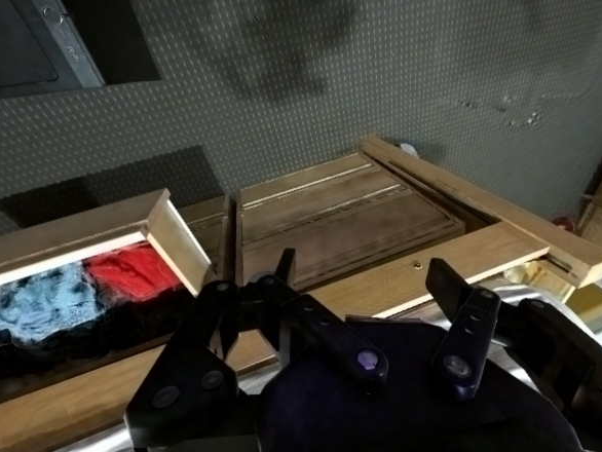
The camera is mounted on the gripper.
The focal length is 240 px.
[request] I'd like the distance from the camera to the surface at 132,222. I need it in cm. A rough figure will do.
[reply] I'd say 51 cm.
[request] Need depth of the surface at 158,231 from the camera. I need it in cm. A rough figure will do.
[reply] It's roughly 55 cm from the lens.
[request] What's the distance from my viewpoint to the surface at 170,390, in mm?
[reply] 61 mm from the camera.
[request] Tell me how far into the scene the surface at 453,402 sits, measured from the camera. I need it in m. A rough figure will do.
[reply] The depth is 0.06 m.
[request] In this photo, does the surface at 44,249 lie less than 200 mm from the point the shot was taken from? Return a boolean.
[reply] false
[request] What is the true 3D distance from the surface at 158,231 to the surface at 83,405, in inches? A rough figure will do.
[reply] It comes to 12 in.
